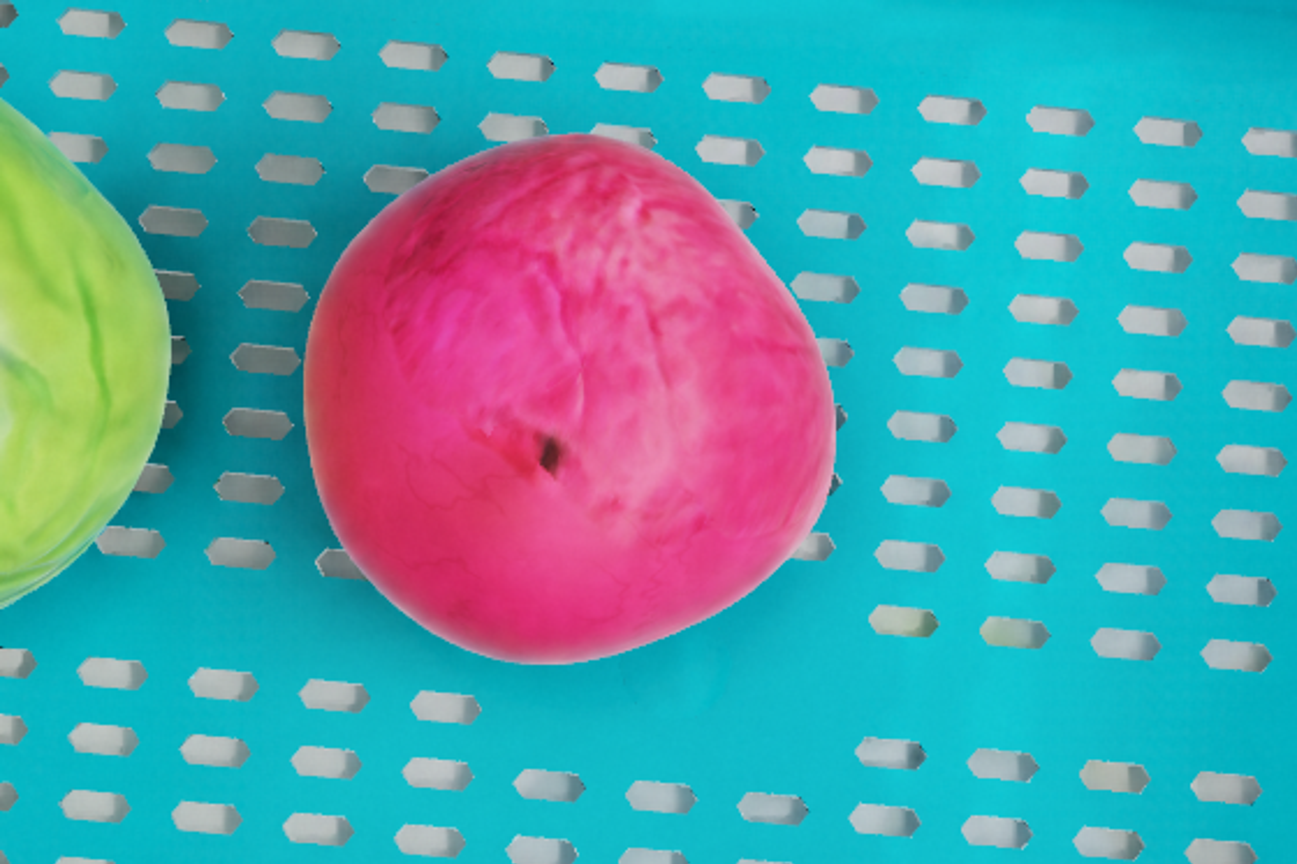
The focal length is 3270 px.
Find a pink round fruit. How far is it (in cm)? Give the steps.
Location: (545, 353)
Edges: (442, 169), (673, 632)
Apparent size = sqrt((673 - 442)^2 + (632 - 169)^2) = 517 px
Real size: about 6.3 cm
Depth = focal length * real size / apparent size = 3270 * 6.3 / 517 = 39.8 cm
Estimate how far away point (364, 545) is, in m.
0.398
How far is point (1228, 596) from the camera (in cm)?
44.6
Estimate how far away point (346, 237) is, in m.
0.450
